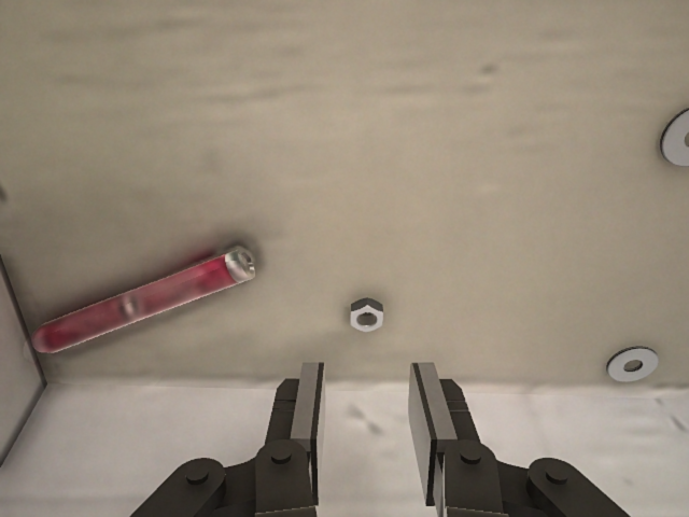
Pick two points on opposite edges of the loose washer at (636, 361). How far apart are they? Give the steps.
Real size ~ 2.0 cm
Endpoints: (609, 375), (655, 352)
Size in pixels = sqrt((655 - 609)**2 + (375 - 352)**2) = 51 px
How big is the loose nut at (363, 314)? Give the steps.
Real size ~ 1.2 cm
Endpoints: (350, 314), (382, 314)
Size in pixels = 382 - 350 = 32 px
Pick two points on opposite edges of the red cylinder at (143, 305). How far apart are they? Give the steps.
Real size ~ 1.1 cm
Endpoints: (136, 288), (147, 316)
Size in pixels = sqrt((147 - 136)**2 + (316 - 288)**2) = 30 px
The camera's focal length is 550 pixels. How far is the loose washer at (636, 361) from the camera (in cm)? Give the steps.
Depth = focal length * real size / size in pixels = 550 * 2.0 / 51 = 21.6 cm
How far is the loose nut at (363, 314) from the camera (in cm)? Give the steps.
Depth = focal length * real size / size in pixels = 550 * 1.2 / 32 = 20.6 cm
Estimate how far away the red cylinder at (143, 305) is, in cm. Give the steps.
Depth = focal length * real size / size in pixels = 550 * 1.1 / 30 = 20.2 cm
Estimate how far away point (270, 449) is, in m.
0.131
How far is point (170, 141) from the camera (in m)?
0.169
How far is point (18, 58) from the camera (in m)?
0.154
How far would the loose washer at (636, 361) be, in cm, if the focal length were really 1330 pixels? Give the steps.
Depth = focal length * real size / size in pixels = 1330 * 2.0 / 51 = 52.2 cm
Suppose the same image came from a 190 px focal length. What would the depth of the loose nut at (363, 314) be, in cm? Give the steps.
Depth = focal length * real size / size in pixels = 190 * 1.2 / 32 = 7.1 cm
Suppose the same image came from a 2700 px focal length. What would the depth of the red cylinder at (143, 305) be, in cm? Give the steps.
Depth = focal length * real size / size in pixels = 2700 * 1.1 / 30 = 99.0 cm
